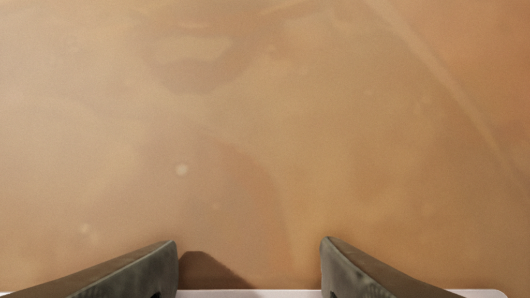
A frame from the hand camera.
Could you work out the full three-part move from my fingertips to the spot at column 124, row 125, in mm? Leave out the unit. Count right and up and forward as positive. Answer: -43, 34, 23
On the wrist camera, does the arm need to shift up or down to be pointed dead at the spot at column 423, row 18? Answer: up
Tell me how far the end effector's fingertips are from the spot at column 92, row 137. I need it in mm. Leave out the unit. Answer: 64
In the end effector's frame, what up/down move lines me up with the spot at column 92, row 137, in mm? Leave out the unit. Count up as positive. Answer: 31
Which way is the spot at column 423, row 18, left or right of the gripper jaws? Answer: right
